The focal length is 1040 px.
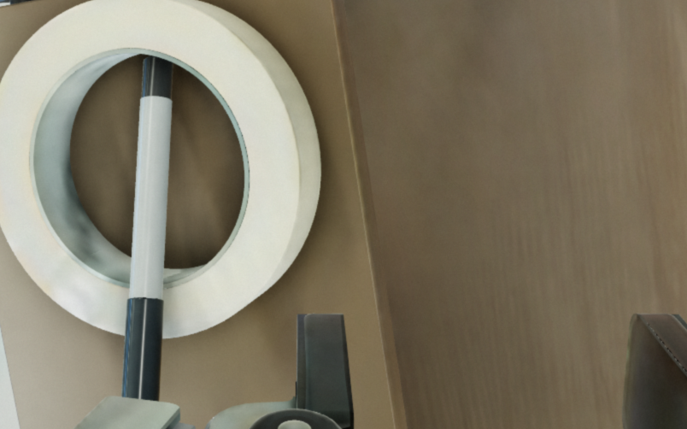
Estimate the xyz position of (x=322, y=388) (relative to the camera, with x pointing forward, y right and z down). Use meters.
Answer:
(0.139, -0.003, 0.023)

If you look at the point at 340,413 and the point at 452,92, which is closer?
the point at 340,413

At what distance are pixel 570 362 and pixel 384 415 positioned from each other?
0.143 metres

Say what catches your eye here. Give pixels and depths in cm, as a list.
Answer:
- marker (148, 211): 33.7 cm
- cream tape roll (283, 138): 32.3 cm

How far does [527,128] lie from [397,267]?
8.8cm

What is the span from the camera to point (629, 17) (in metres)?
0.438

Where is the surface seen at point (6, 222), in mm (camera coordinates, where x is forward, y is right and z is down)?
(354, -116, 3)

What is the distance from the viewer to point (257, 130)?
325 mm

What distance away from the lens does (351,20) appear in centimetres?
46.7

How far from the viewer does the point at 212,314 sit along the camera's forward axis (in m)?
0.340

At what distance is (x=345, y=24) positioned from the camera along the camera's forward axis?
1.147ft

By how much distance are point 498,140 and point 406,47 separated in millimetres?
58

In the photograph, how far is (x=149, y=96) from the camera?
344mm

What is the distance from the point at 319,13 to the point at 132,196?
9.4 cm

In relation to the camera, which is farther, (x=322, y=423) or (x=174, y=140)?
(x=174, y=140)

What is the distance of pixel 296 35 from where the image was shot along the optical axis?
1.122 ft

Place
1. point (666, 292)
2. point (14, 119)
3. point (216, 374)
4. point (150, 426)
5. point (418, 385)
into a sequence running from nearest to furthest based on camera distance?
1. point (150, 426)
2. point (14, 119)
3. point (216, 374)
4. point (666, 292)
5. point (418, 385)

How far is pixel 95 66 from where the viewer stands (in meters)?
0.346
